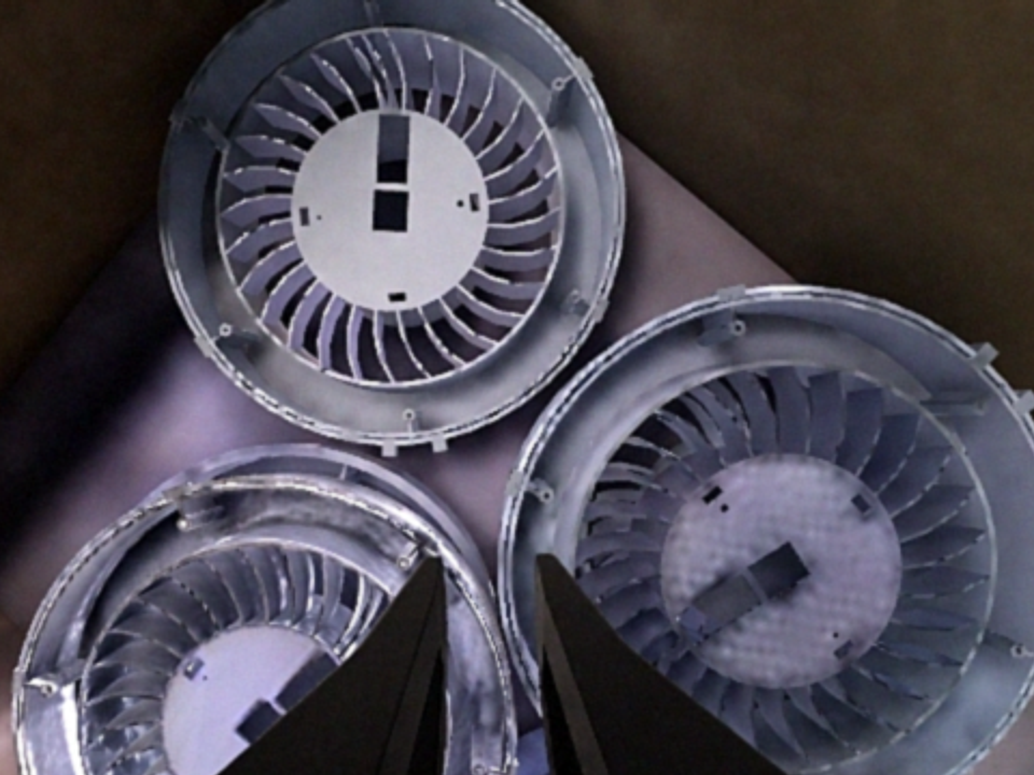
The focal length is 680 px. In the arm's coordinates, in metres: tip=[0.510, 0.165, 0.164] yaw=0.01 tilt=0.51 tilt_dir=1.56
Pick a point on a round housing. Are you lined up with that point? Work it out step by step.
Round housing: pixel (944, 483)
Spot straight below the gripper: (486, 483)
Offset right in the image ≈ 0.136 m
Offset up in the image ≈ 0.002 m
Image right, in the arm's axes = (cos(yaw), sin(yaw)) = (cos(0.01), sin(0.01)) = (1.000, 0.010)
Image up, in the arm's axes = (-sin(yaw), cos(yaw)) = (-0.010, 1.000)
Move = offset right · image right + offset up · image up = 0.136 · (1.000, 0.010) + 0.002 · (-0.010, 1.000) = (0.136, 0.003) m
Goal = tip + move = (0.510, 0.165) + (0.136, 0.003) = (0.646, 0.168) m
Distance to move = √(0.136² + 0.003²) = 0.136 m
Lined up (within 0.02 m)? 0.136 ≥ 0.02, so no
